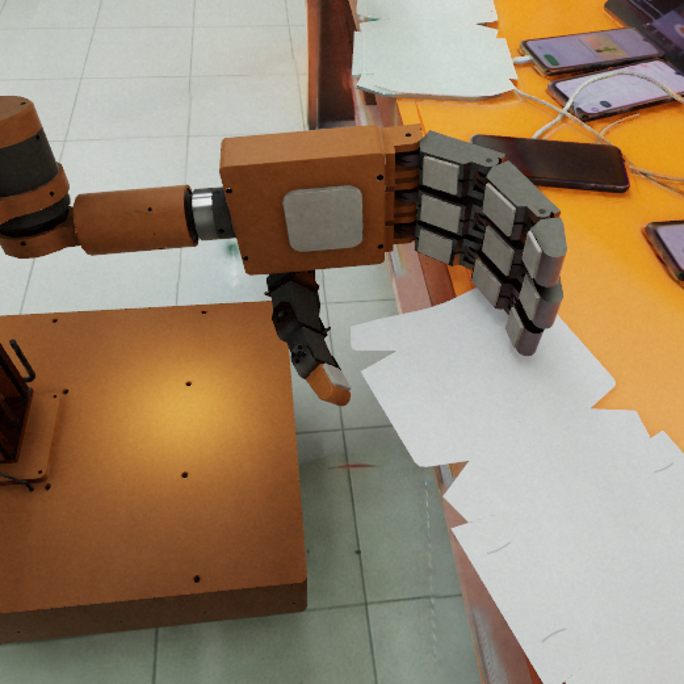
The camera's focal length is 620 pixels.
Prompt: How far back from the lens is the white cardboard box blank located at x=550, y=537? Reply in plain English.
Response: 15.9 inches from the camera.

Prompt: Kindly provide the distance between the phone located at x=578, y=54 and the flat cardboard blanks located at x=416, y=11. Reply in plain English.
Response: That's roughly 8.9 inches.

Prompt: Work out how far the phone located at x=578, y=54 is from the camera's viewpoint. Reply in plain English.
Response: 31.5 inches or so.

